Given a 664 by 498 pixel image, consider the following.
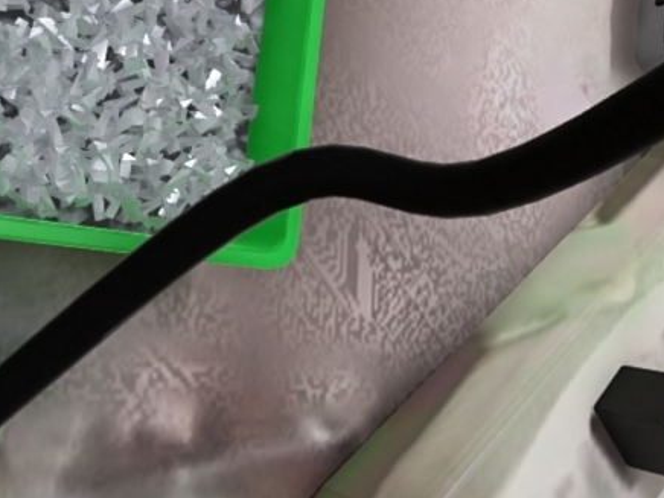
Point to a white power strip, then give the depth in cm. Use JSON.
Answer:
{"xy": [631, 297], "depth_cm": 22.0}

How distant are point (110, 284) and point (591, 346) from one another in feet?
0.418

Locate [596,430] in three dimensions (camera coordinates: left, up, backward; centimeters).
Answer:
(-6.1, -4.1, -21.1)

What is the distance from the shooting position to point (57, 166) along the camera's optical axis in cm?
15.4

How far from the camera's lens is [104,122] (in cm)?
15.6

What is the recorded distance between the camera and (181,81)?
6.45 inches

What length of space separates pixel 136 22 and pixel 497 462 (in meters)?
0.116

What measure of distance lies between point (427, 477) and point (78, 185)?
0.093m

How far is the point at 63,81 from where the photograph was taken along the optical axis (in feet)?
0.504

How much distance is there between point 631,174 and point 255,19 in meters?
0.136

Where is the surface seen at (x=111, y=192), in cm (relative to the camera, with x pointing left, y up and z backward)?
(3.9, 1.0, -16.0)

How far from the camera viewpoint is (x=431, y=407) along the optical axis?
21.0 centimetres

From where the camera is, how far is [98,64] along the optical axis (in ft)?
0.513

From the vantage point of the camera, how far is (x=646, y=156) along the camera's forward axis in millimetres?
267

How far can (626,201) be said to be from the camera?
25.0 cm
